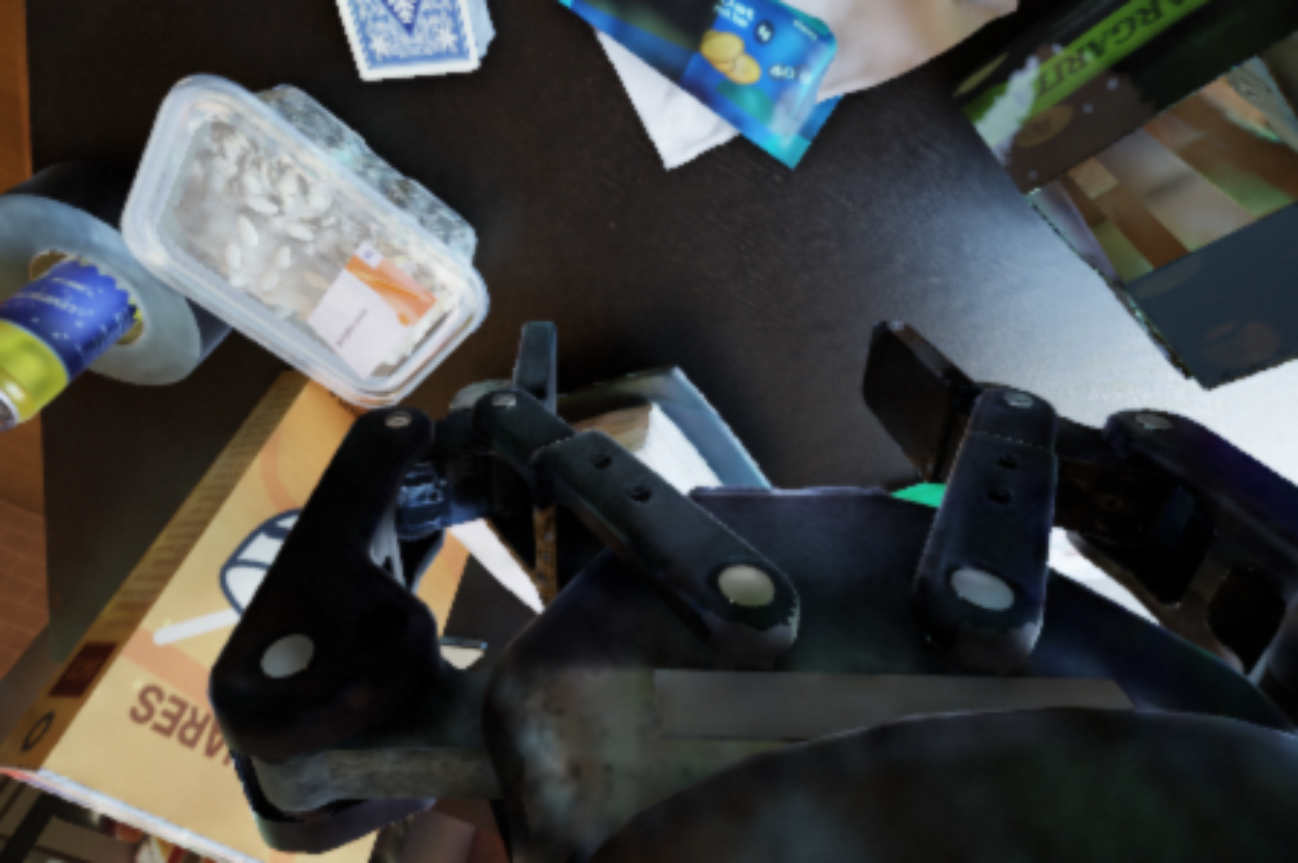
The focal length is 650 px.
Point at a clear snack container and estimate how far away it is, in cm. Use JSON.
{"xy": [334, 253], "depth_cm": 34.5}
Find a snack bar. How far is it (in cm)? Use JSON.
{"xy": [693, 27], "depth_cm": 28.7}
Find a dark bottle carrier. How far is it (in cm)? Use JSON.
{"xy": [1264, 241], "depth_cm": 20.3}
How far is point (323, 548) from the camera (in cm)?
8.5
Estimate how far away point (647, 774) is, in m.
0.060
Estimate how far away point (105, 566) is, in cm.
82.9
